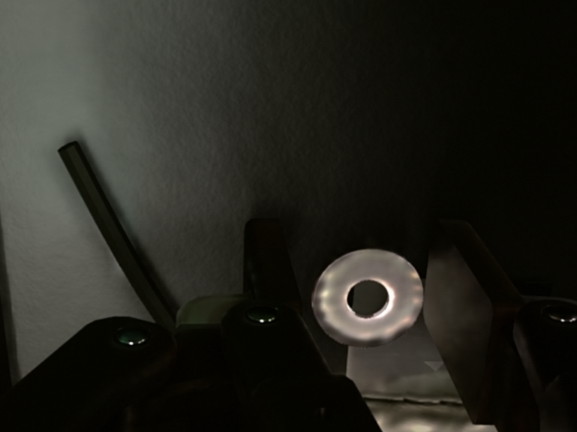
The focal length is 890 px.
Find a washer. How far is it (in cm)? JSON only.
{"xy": [377, 261], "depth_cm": 17.9}
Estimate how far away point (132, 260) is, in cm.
17.6
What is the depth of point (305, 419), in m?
0.096
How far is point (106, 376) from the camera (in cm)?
11.1
